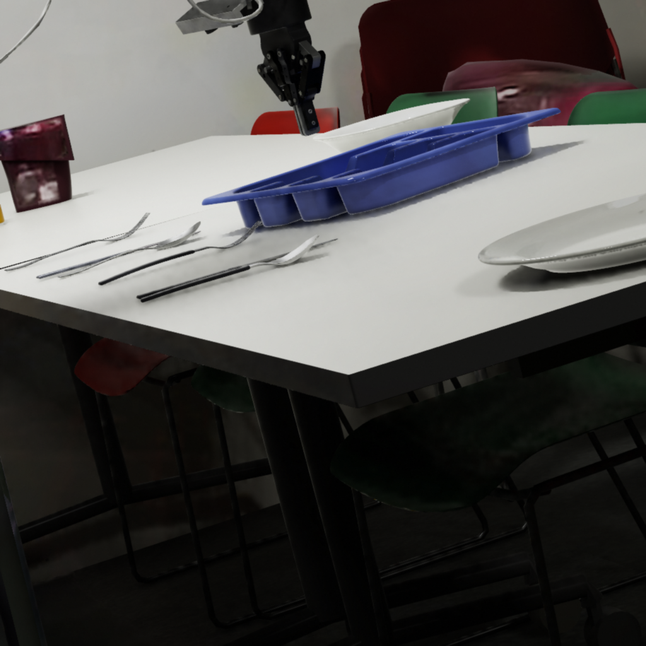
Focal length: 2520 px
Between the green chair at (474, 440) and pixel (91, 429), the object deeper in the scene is pixel (91, 429).
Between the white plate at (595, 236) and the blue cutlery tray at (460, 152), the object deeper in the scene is the blue cutlery tray.
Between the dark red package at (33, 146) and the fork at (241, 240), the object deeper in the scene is the dark red package.
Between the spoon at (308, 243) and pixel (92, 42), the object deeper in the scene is pixel (92, 42).
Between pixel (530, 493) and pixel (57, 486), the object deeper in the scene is pixel (57, 486).
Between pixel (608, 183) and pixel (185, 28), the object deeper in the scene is pixel (185, 28).
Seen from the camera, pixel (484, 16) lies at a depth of 4.82m.
